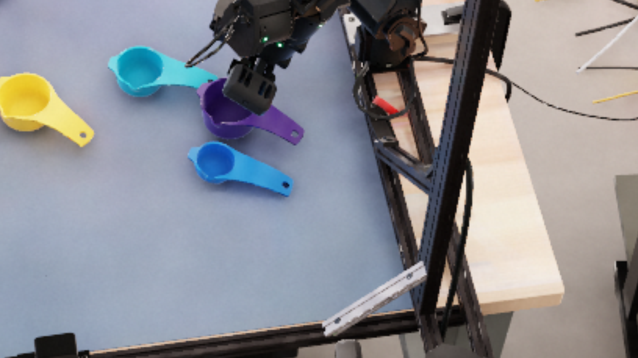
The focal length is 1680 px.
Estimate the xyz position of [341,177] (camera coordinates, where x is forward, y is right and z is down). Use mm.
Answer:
(2106, 28, -2)

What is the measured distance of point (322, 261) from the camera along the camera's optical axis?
203.3 centimetres

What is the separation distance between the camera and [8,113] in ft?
6.998

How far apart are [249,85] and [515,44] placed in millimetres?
1441

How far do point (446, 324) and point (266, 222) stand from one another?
267mm

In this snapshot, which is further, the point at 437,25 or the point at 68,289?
the point at 437,25

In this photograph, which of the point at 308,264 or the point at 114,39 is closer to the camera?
the point at 308,264

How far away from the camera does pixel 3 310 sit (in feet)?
6.467

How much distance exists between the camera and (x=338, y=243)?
6.726 ft

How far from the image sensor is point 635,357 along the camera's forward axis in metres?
2.862

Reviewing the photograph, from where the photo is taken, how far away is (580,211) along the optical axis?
3131mm

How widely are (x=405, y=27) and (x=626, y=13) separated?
1453mm

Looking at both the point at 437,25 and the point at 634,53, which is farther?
the point at 634,53

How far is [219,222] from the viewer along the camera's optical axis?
205.8 cm

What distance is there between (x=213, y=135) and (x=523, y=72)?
1306 millimetres

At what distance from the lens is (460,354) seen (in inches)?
63.93

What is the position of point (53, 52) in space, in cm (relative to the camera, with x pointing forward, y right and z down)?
(219.6, -34.6, -16.5)
